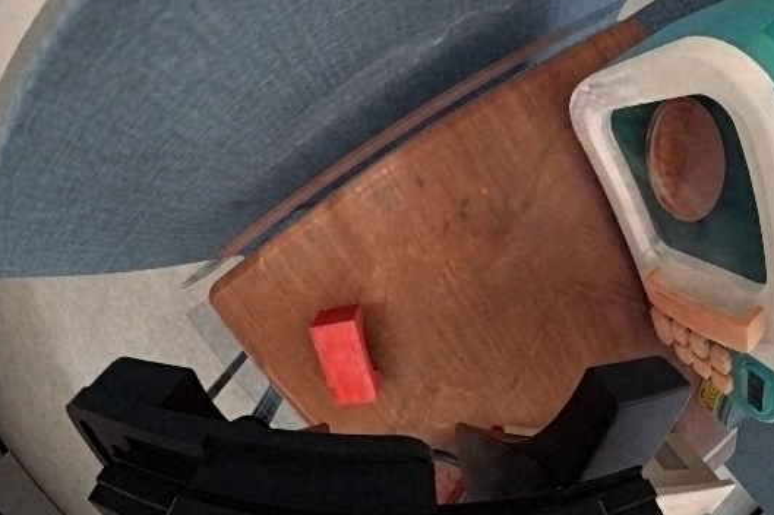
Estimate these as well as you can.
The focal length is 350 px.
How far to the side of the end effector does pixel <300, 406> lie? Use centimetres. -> 7.1 centimetres to the left
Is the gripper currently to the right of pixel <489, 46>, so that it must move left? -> no
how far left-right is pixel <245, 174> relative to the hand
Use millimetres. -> 110 millimetres to the left
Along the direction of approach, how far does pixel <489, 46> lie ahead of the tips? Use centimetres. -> 20.6 centimetres
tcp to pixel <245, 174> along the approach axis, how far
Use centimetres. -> 13.3 centimetres
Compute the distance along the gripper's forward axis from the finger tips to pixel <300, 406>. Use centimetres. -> 8.1 centimetres
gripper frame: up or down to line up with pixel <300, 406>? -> down
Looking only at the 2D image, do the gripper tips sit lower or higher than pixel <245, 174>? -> lower
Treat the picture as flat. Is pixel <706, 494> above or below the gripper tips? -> below
